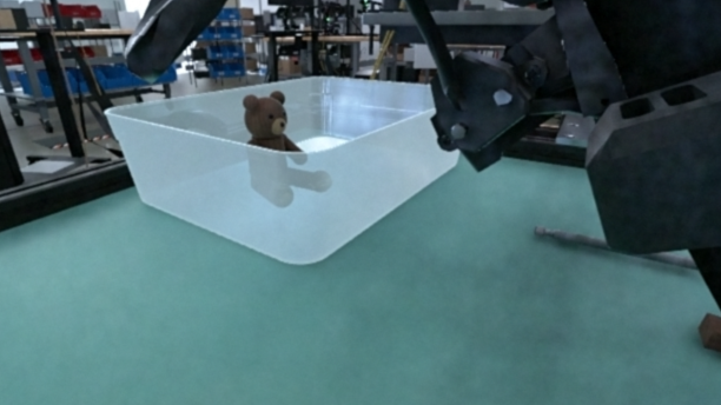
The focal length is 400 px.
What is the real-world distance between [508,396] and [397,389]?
0.04 meters

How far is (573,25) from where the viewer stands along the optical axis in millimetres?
137

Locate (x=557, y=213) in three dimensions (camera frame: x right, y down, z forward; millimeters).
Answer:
(137, 8, 290)

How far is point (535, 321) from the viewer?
182mm

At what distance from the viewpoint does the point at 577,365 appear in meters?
0.16

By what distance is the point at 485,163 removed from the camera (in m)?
0.17

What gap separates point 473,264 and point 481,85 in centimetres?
11.4

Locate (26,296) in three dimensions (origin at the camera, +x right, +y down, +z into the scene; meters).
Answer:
(-0.163, 0.046, 0.181)

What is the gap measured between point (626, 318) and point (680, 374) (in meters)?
0.03

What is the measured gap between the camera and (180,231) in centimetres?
24.7

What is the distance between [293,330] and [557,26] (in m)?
0.15

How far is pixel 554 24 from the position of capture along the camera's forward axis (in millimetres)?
144

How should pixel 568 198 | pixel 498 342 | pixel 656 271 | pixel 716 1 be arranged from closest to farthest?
pixel 716 1
pixel 498 342
pixel 656 271
pixel 568 198

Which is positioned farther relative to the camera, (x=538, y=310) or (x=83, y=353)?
(x=538, y=310)

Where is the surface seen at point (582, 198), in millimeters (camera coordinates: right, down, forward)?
(168, -2, 317)

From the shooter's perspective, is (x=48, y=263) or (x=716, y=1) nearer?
(x=716, y=1)

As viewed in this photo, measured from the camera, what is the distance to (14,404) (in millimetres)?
128

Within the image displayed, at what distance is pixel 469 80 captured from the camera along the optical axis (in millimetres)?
142

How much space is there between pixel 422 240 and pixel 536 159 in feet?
0.69

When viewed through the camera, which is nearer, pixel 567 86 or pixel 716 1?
pixel 716 1

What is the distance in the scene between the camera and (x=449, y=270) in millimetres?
218

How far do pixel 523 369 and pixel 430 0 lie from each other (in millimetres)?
903

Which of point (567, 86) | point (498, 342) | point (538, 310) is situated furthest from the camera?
point (538, 310)
